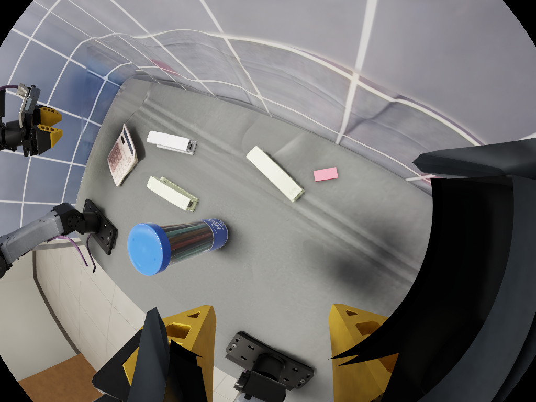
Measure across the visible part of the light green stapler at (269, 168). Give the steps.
Actual size ~ 12.1 cm
Edge pixels: (251, 150), (298, 196)
Size in the image = sqrt((298 - 251)**2 + (196 - 150)**2) = 66 px
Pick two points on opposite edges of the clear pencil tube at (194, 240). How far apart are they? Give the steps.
Actual size ~ 5.8 cm
Edge pixels: (190, 220), (198, 255)
Size in the image = sqrt((198 - 190)**2 + (255 - 220)**2) = 36 px
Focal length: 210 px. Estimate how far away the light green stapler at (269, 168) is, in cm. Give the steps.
Depth = focal length * actual size / size in the image = 210 * 12.1 / 66 = 38.5 cm
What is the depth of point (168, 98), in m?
0.480
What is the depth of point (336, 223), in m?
0.377
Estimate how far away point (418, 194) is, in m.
0.342
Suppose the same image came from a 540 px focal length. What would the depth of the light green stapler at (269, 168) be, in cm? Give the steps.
Depth = focal length * actual size / size in the image = 540 * 12.1 / 66 = 99.0 cm
